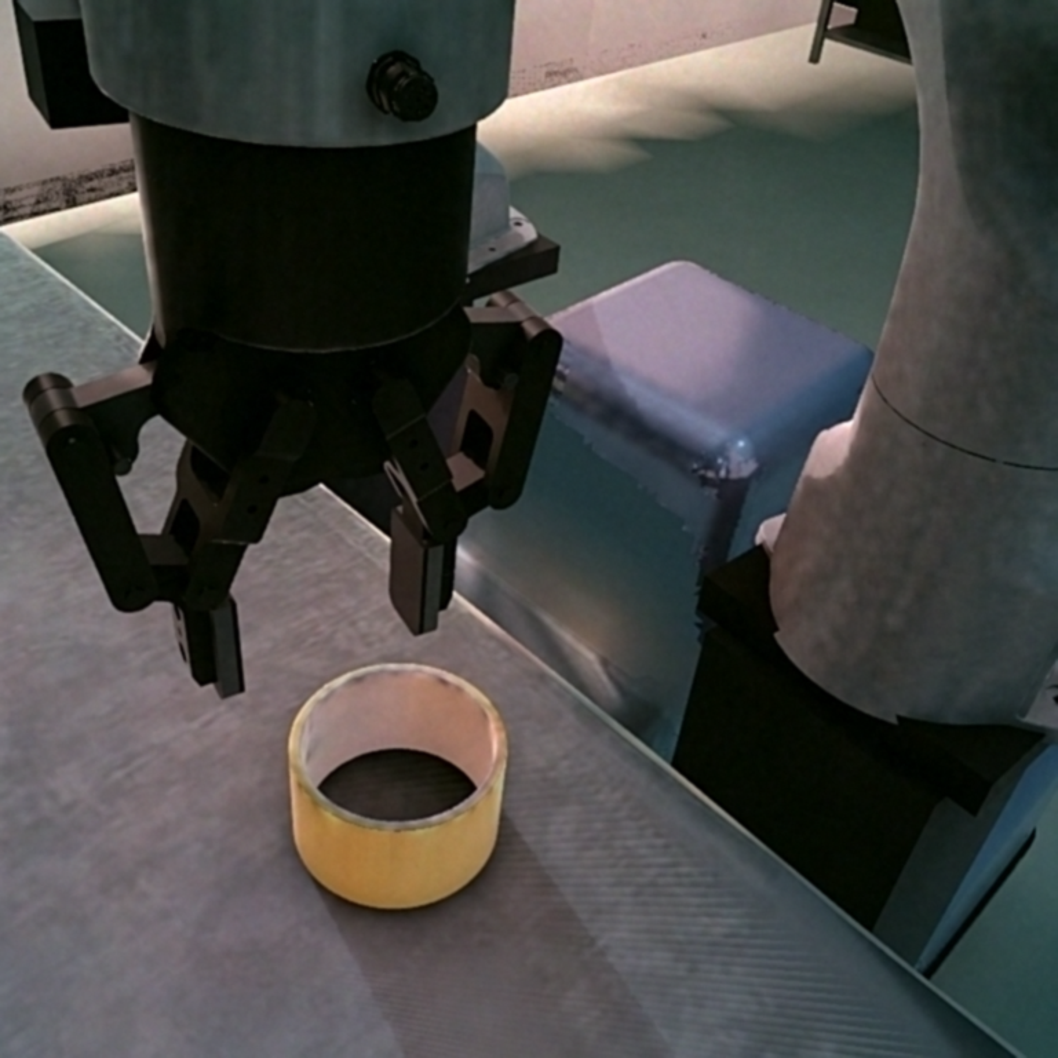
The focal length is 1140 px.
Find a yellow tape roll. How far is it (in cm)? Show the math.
Pixel: (452, 841)
Endpoints: (398, 664), (398, 907)
Span in pixels = 907 - 664 = 243 px
Physical span ≈ 9.8 cm
Depth = focal length · physical span / span in pixels = 1140 · 9.8 / 243 = 46.0 cm
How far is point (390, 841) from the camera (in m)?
0.423
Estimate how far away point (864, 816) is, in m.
0.557
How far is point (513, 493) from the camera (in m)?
0.337
